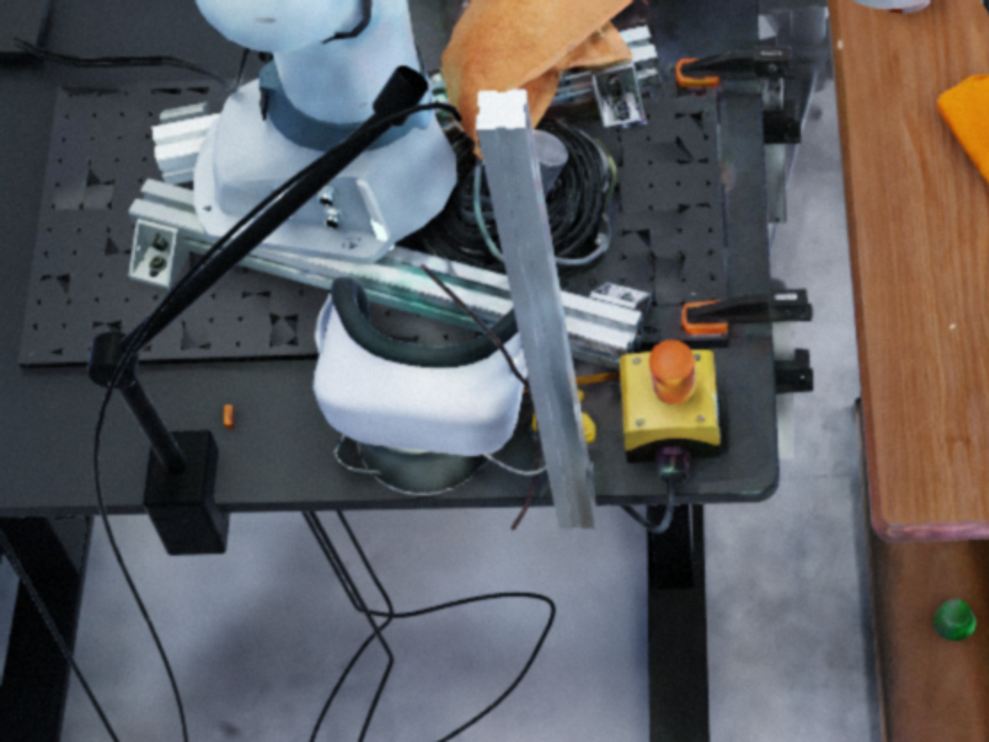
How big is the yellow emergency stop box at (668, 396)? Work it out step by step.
Physical size: about 11.4 cm
Opposite edges: (665, 341), (674, 478)
Size in the image = sqrt((674 - 665)^2 + (478 - 341)^2) = 137 px
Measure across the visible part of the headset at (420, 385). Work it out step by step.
Physical size: about 16.9 cm
Opposite edges: (316, 343), (514, 424)
Size in the image = sqrt((514 - 316)^2 + (424 - 343)^2) = 214 px
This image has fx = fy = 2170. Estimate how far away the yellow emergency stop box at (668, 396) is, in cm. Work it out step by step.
Distance from the camera = focal length * physical size / size in the image = 2170 * 11.4 / 137 = 180.6 cm
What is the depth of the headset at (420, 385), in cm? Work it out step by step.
Distance from the camera = focal length * physical size / size in the image = 2170 * 16.9 / 214 = 171.4 cm
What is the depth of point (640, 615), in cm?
252.7
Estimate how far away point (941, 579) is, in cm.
248.1
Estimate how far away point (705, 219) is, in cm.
189.2
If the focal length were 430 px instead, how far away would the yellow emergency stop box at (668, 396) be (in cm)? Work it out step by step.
Distance from the camera = focal length * physical size / size in the image = 430 * 11.4 / 137 = 35.8 cm
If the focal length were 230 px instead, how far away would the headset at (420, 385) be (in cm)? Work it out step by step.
Distance from the camera = focal length * physical size / size in the image = 230 * 16.9 / 214 = 18.2 cm
